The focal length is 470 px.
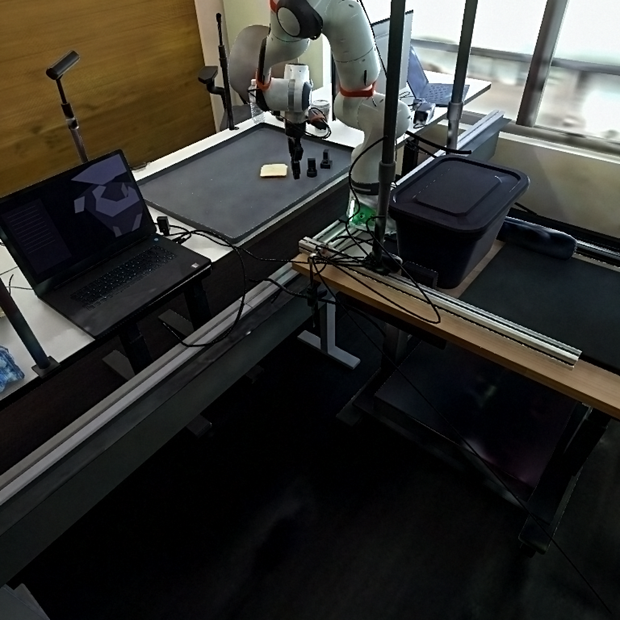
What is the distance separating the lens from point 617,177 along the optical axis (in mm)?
2611

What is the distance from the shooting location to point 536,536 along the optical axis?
1.427m

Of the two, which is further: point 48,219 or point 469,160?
point 469,160

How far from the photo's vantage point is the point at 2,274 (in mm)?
1440

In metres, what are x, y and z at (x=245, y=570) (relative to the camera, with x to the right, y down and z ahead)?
(-0.203, 0.822, 1.496)

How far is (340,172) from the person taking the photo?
1.848 m

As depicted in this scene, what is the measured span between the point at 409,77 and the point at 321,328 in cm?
140.0

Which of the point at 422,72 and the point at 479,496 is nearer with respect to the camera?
the point at 479,496

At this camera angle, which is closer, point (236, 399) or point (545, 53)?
point (236, 399)

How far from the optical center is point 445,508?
63.85 inches

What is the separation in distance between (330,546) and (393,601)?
0.798 feet

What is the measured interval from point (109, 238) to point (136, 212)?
121 mm

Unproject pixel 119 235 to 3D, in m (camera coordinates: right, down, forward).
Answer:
(-0.585, -0.230, 1.457)

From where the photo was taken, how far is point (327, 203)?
319.9 cm

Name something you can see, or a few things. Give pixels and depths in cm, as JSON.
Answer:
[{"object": "black laptop", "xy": [103, 267], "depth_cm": 141.8}]

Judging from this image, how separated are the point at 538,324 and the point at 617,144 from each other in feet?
6.702

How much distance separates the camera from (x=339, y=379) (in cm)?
206.0

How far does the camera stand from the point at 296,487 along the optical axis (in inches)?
66.79
